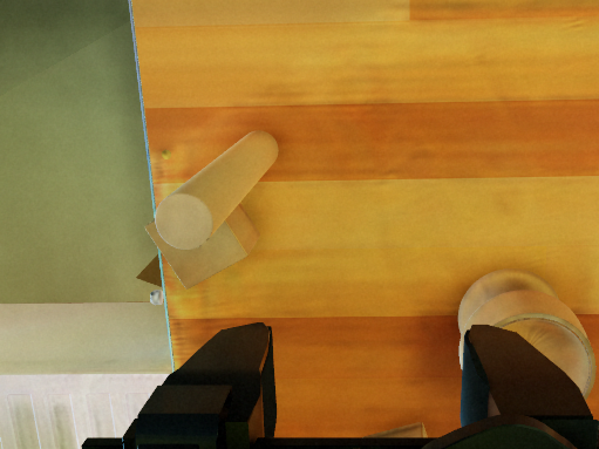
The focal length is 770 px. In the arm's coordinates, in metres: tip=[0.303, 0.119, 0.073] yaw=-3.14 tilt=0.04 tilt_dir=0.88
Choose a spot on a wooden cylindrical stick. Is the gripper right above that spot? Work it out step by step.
Wooden cylindrical stick: at (195, 215)
Going straight down, the gripper lands at: (380, 215)
Gap right in the image: about -0.046 m
Gap up in the image: about 0.029 m
Image right, in the arm's axes = (cos(yaw), sin(yaw)) = (cos(-3.14), sin(-3.14)) = (-1.000, -0.002)
Image up, in the arm's axes = (-sin(yaw), cos(yaw)) = (0.002, -1.000)
Move = gap right * image right + gap up * image up = -0.046 * (-1.000, -0.002) + 0.029 * (0.002, -1.000) = (0.046, -0.029) m
Target = tip + move = (0.303, 0.119) + (0.046, -0.029) = (0.349, 0.090) m
Length of the move = sqrt(0.046^2 + (-0.029)^2) = 0.054 m
Lined up (within 0.02 m)? 0.054 >= 0.02, so no
